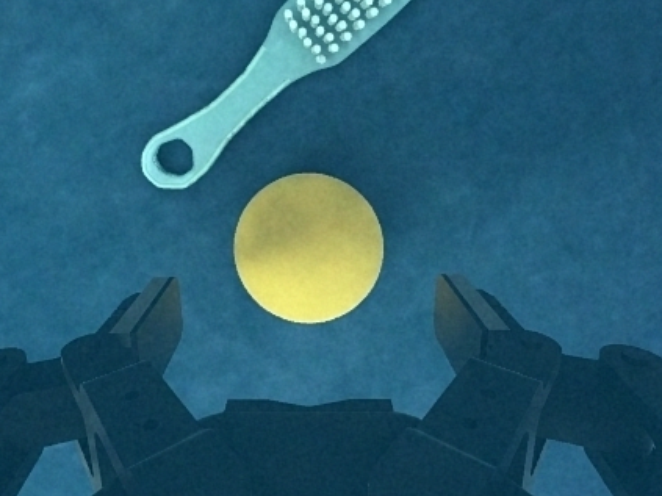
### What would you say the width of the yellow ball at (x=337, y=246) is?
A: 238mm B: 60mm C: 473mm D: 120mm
B

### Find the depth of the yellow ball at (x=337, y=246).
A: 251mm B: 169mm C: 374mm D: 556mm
B

